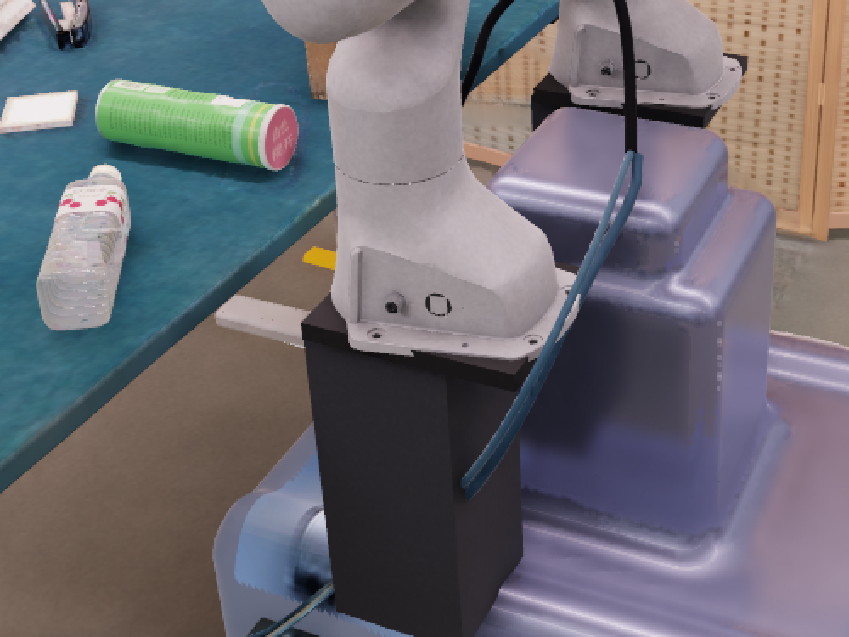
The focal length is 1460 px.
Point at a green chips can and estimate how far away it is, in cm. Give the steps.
Location: (175, 124)
Endpoints: (177, 151), (188, 90)
Apparent size = √((188 − 177)² + (151 − 90)²) = 62 px
Actual size ≈ 6.5 cm
Distance from the camera = focal length × actual size / apparent size = 1460 × 6.5 / 62 = 153.1 cm
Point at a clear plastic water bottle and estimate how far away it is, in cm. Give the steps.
Location: (104, 221)
Endpoints: (47, 245), (121, 261)
Apparent size = √((121 − 47)² + (261 − 245)²) = 76 px
Actual size ≈ 6.9 cm
Distance from the camera = focal length × actual size / apparent size = 1460 × 6.9 / 76 = 132.6 cm
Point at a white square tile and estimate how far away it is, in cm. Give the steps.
Location: (46, 112)
Endpoints: (1, 116), (76, 107)
Apparent size = √((76 − 1)² + (116 − 107)²) = 76 px
Actual size ≈ 8.1 cm
Distance from the camera = focal length × actual size / apparent size = 1460 × 8.1 / 76 = 155.6 cm
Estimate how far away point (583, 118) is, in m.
1.558
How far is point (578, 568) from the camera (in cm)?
150.3
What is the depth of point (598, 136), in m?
1.519
